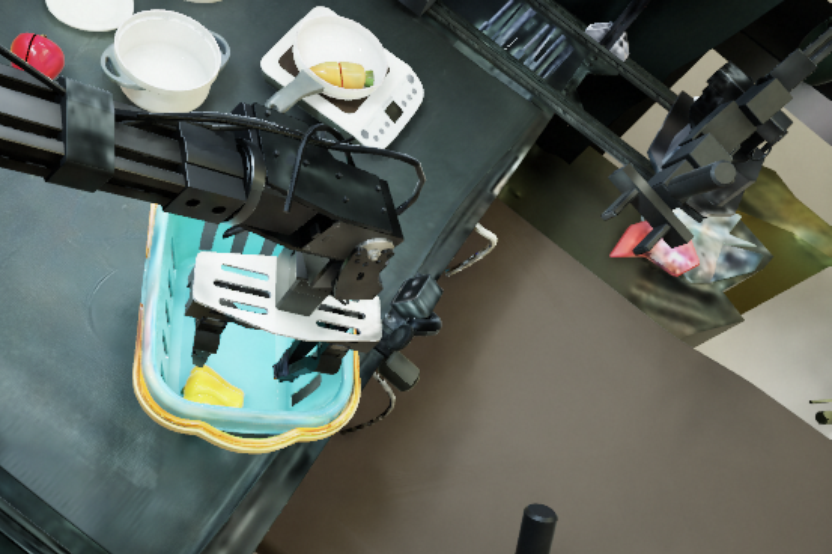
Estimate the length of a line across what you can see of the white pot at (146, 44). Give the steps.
Physical size ≈ 11.5 cm
Edges: (116, 32), (209, 89)
Size in the image = √((209 − 116)² + (89 − 32)²) = 109 px
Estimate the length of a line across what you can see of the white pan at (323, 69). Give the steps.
Physical size ≈ 10.3 cm
Edges: (293, 56), (373, 92)
Size in the image = √((373 − 293)² + (92 − 56)²) = 88 px
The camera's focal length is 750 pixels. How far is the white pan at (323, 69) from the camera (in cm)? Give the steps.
Depth = focal length × physical size / size in the image = 750 × 10.3 / 88 = 87.8 cm
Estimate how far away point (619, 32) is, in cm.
113.6
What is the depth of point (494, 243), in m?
1.034
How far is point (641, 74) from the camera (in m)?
1.167
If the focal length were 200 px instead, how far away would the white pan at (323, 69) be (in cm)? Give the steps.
Depth = focal length × physical size / size in the image = 200 × 10.3 / 88 = 23.4 cm
